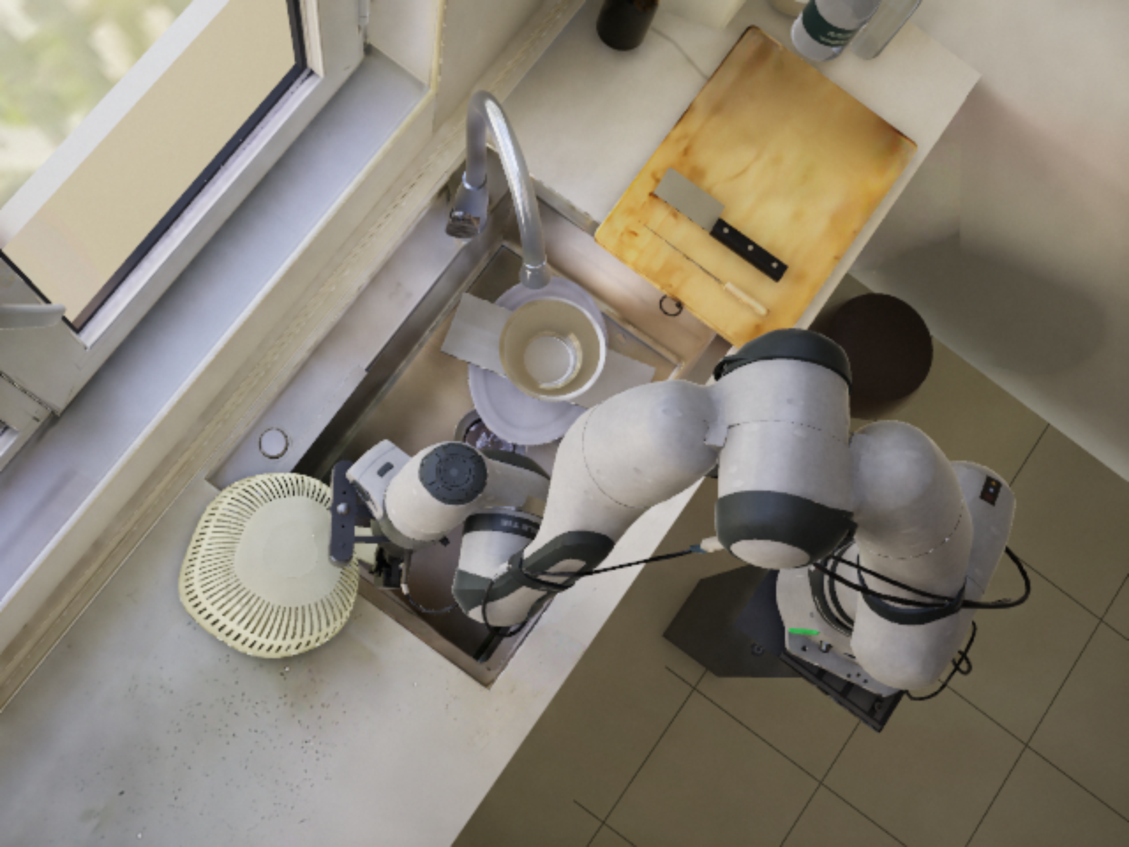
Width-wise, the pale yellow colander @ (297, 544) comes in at 0.7 feet.
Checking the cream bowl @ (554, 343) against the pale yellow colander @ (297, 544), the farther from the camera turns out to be the cream bowl.
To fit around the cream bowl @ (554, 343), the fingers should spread 0.5 feet.
